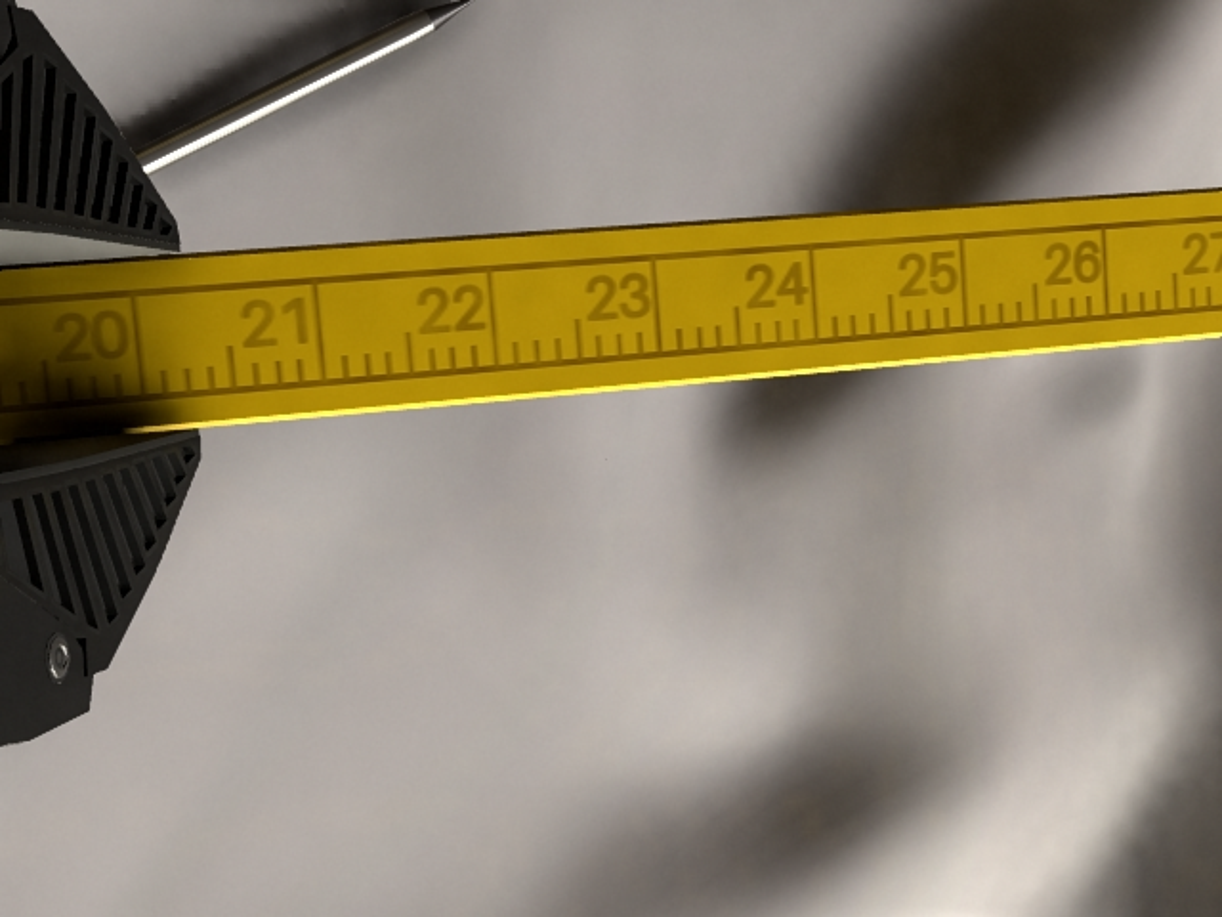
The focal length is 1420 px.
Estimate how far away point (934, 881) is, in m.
0.418
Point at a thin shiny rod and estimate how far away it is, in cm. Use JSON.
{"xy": [363, 58], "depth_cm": 36.5}
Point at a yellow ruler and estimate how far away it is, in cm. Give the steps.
Location: (491, 319)
Endpoints: (605, 227), (615, 389)
Apparent size = sqrt((615 - 605)^2 + (389 - 227)^2) = 162 px
Physical size ≈ 2.5 cm
Depth = focal length * physical size / apparent size = 1420 * 2.5 / 162 = 21.9 cm
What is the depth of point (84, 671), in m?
0.165
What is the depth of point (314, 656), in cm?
38.3
